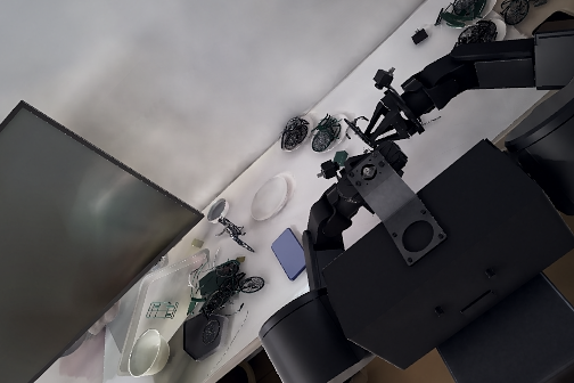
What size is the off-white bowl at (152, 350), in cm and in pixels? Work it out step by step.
Real size ≈ 12.5 cm
Edge pixels: (134, 377), (161, 336)
Apparent size = √((161 − 134)² + (377 − 336)²) = 49 px
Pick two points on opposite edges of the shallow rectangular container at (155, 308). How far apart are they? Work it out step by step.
Real size ≈ 39.7 cm
Edge pixels: (119, 358), (200, 250)
Apparent size = √((200 − 119)² + (358 − 250)²) = 135 px
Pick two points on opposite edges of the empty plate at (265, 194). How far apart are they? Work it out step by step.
Real size ≈ 14.3 cm
Edge pixels: (255, 218), (283, 178)
Apparent size = √((283 − 255)² + (218 − 178)²) = 49 px
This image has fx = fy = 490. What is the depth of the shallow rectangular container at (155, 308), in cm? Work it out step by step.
Depth = focal length × real size / apparent size = 490 × 39.7 / 135 = 144.1 cm
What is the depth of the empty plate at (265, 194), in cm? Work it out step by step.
Depth = focal length × real size / apparent size = 490 × 14.3 / 49 = 143.0 cm
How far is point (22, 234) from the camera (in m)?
1.30
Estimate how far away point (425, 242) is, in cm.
54.9
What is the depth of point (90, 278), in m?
1.45
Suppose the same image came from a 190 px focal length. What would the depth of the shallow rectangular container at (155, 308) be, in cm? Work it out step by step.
Depth = focal length × real size / apparent size = 190 × 39.7 / 135 = 55.9 cm
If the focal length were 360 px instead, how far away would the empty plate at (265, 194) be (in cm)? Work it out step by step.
Depth = focal length × real size / apparent size = 360 × 14.3 / 49 = 105.1 cm
